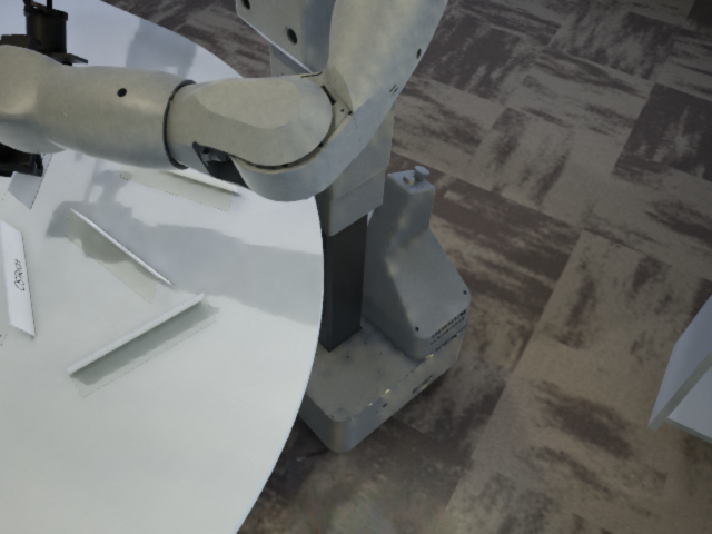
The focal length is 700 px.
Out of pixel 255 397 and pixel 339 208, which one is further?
pixel 339 208

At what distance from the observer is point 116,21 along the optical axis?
56.25 inches

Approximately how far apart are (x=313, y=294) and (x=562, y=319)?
146.0cm

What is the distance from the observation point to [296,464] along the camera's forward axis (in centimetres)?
194.6

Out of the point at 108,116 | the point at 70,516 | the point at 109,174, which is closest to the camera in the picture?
the point at 108,116

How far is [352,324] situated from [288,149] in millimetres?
1247

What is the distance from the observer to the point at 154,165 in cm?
73.4

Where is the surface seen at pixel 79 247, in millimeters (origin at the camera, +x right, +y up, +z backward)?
(-420, 30, -1062)

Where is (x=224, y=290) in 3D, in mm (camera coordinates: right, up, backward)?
(-193, -35, -1020)

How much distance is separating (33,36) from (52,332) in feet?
1.478

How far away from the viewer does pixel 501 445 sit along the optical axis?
200.0 cm

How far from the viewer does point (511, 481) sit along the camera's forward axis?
1.936m

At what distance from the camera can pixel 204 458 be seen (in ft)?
2.829

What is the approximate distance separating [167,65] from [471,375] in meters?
1.288

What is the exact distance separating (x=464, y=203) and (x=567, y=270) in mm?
451

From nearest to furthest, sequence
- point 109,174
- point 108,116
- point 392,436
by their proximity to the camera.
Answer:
point 108,116 → point 109,174 → point 392,436

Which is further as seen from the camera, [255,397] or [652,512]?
[652,512]

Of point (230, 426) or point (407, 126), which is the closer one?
point (230, 426)

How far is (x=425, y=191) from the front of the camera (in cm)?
172.4

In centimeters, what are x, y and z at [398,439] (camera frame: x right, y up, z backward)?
(12.3, -49.5, -200.1)

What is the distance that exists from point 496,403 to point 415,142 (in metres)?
1.154

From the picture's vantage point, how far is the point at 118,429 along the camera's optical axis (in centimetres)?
88.2

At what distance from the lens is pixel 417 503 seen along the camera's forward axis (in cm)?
189.0
